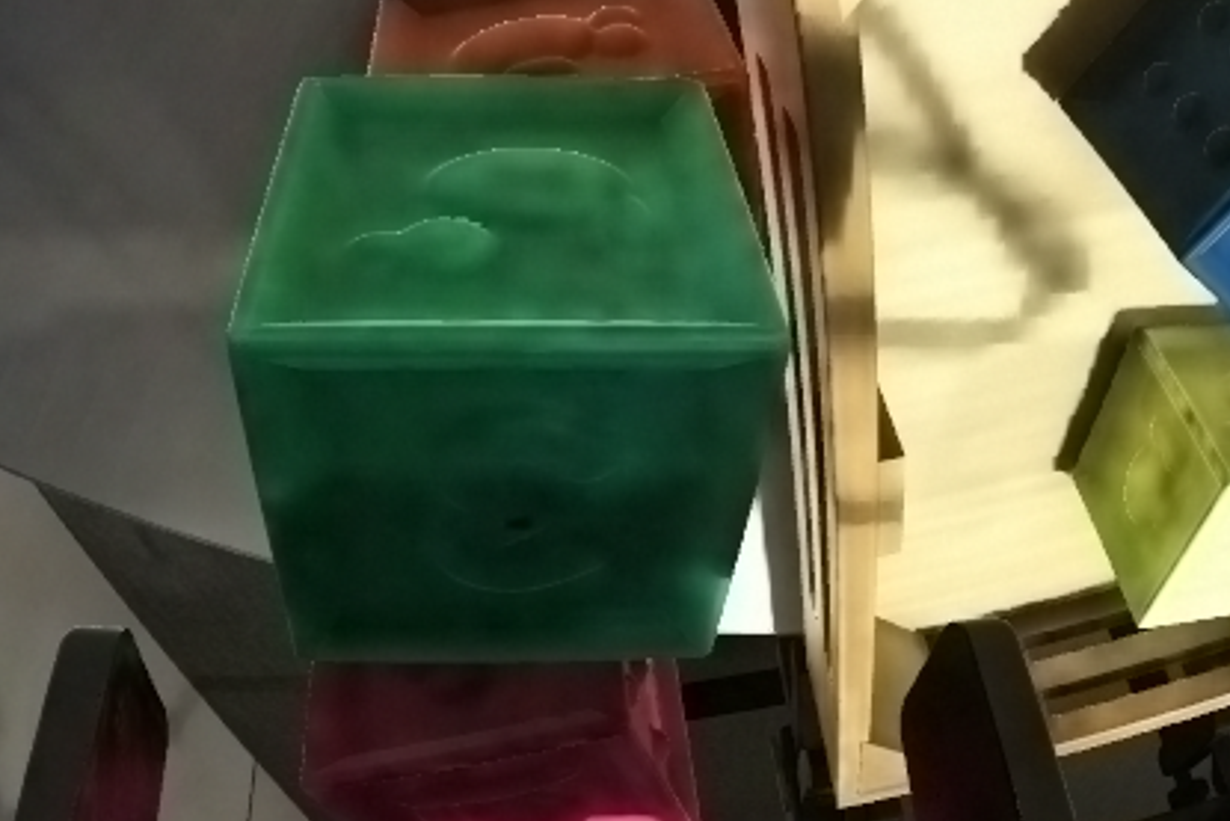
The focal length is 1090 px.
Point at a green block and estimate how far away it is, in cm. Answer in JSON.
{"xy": [543, 351], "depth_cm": 10.0}
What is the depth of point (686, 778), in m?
0.192
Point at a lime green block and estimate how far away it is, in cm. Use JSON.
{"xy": [1195, 472], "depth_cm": 21.0}
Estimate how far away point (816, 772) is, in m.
0.397
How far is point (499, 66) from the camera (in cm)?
15.9
